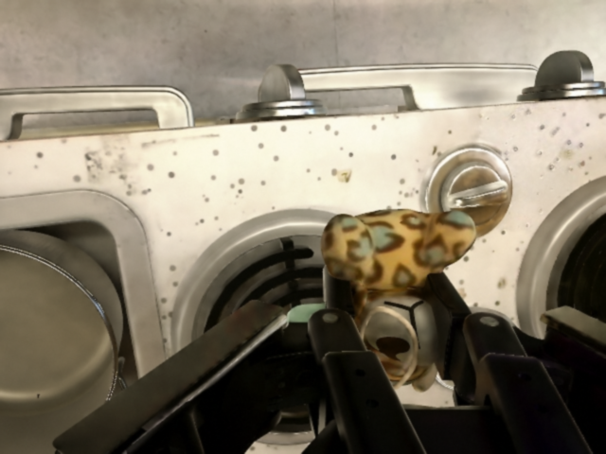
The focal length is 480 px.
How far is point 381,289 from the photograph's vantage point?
16.0 centimetres

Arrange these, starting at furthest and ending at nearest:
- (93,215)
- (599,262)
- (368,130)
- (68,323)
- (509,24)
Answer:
(509,24), (68,323), (599,262), (368,130), (93,215)

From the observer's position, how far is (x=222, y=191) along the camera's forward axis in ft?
0.798

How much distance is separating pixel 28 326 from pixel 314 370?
0.255 metres

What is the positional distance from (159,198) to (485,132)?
0.579ft

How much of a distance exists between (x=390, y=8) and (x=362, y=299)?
2.508ft

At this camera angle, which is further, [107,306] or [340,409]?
[107,306]

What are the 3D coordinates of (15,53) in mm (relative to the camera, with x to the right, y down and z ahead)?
(-422, -255, 708)

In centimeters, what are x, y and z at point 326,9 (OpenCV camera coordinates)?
(3.7, -35.1, 77.8)

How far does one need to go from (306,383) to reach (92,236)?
0.224 m

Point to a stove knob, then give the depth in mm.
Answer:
(481,197), 248 mm

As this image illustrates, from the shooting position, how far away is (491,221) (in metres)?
0.270

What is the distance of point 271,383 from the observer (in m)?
0.118

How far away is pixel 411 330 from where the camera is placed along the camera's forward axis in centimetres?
13.5

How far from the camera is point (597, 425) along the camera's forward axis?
0.112 meters

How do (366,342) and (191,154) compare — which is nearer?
(366,342)

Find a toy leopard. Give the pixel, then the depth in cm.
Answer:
(359,250), 14.4 cm

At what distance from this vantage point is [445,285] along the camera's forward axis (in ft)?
0.492

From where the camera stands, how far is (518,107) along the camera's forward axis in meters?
0.264
